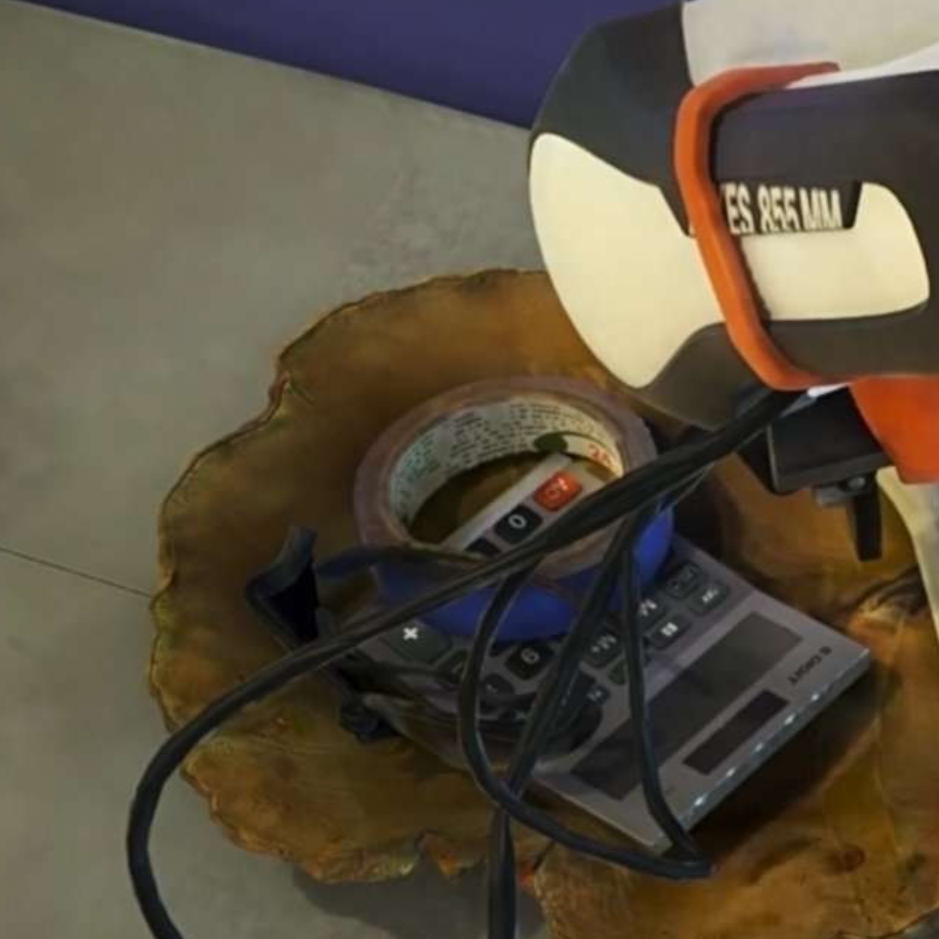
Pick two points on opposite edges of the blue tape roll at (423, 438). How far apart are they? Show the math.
True size ≈ 9.0 cm
Edge pixels: (354, 492), (625, 403)
Size in the image = √((625 − 354)² + (492 − 403)²) = 285 px
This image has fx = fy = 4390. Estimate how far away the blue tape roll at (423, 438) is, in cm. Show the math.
Depth = focal length × true size / size in the image = 4390 × 9.0 / 285 = 138.6 cm
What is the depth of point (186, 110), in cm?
155.5
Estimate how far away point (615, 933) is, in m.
1.29
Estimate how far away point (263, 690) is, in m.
1.02
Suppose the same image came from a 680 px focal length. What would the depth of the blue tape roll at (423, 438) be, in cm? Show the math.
Depth = focal length × true size / size in the image = 680 × 9.0 / 285 = 21.5 cm
